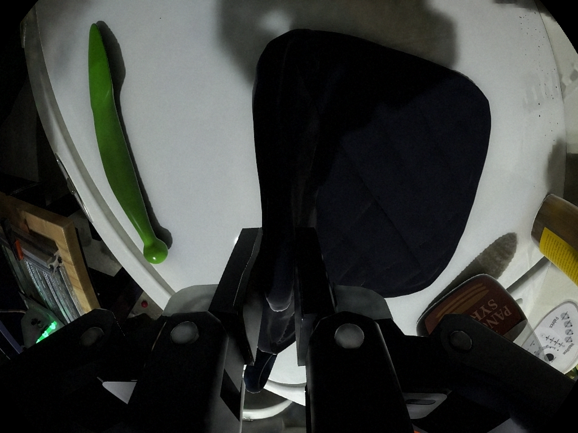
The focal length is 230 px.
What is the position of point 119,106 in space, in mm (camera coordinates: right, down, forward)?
(-106, -69, 104)

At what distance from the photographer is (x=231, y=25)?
8.9 centimetres

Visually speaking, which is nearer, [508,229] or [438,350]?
[438,350]

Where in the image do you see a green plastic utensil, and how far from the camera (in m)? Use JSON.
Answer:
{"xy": [102, 110], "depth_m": 0.093}

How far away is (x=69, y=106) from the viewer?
9.7 cm

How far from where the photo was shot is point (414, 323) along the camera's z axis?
0.18 m

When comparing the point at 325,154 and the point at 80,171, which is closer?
the point at 325,154

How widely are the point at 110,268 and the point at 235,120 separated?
5.834ft

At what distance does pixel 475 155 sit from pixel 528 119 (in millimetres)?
85

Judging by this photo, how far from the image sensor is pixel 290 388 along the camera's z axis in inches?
9.56

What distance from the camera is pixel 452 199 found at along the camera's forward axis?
0.408 ft

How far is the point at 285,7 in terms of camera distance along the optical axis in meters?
0.09

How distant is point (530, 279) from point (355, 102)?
340 millimetres

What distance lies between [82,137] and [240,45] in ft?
0.42

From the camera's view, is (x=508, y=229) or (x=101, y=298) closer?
(x=508, y=229)

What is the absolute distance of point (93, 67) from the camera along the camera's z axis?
0.266 feet

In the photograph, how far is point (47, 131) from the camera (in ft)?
0.47

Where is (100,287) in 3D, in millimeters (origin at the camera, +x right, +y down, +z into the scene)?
(-544, 206, 478)
